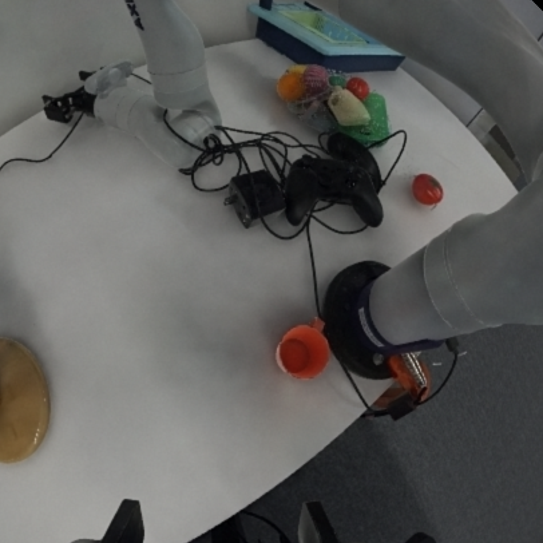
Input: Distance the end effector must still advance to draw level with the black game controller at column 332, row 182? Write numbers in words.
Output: Ten inches
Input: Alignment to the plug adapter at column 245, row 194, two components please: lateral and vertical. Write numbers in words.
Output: One inch right, nine inches up
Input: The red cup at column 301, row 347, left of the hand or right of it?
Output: Right
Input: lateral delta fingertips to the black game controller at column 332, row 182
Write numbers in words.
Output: Six inches right
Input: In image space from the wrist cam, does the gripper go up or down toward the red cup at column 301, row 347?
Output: Up
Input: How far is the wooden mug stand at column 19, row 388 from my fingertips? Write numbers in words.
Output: Twelve inches
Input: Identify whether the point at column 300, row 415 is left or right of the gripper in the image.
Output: Right
